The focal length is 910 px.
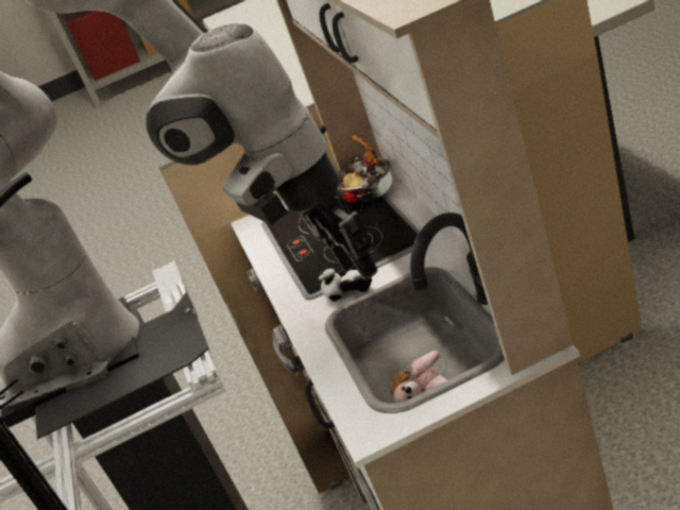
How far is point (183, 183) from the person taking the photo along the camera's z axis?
1499 millimetres

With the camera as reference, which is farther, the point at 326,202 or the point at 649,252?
the point at 649,252

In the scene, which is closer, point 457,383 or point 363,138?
point 457,383

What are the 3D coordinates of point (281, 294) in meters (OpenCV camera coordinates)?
(-0.085, 0.058, 1.321)

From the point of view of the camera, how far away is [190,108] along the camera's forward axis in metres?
1.013

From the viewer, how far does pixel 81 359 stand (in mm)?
1269

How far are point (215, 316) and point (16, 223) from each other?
1480 millimetres

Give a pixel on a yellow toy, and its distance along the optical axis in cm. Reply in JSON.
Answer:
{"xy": [355, 179], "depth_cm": 144.2}

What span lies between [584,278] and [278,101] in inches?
41.85

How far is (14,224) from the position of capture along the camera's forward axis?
1.160m

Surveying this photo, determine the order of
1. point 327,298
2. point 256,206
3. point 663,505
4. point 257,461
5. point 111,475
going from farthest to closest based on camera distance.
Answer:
point 257,461, point 663,505, point 111,475, point 327,298, point 256,206

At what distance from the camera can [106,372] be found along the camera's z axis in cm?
126.5

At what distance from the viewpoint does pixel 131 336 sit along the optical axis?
1309mm

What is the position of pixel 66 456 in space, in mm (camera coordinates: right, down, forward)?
(-345, 254, 1149)

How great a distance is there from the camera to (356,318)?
4.072 feet

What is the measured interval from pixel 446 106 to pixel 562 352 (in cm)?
34.2

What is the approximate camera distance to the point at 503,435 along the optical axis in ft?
3.492

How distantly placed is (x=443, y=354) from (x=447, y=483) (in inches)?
7.18
